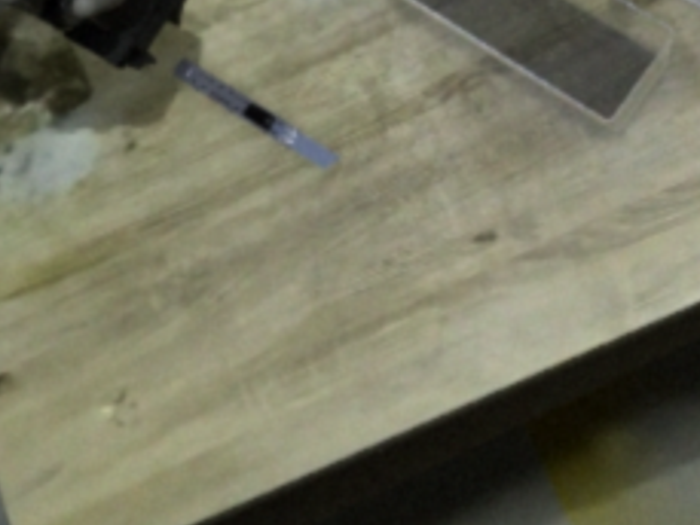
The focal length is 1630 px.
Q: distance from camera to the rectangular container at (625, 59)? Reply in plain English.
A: 1.51 m.
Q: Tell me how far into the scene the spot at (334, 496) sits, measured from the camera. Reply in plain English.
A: Roughly 1.84 m.
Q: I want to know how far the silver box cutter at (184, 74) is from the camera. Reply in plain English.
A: Close to 1.63 m.
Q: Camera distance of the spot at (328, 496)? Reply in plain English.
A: Estimated at 1.82 m.
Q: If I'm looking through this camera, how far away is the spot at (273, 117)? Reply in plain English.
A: About 1.59 m.
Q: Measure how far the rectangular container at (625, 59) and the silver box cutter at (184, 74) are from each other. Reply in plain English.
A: Roughly 0.44 m.
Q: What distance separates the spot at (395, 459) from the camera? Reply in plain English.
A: 1.79 m, roughly.
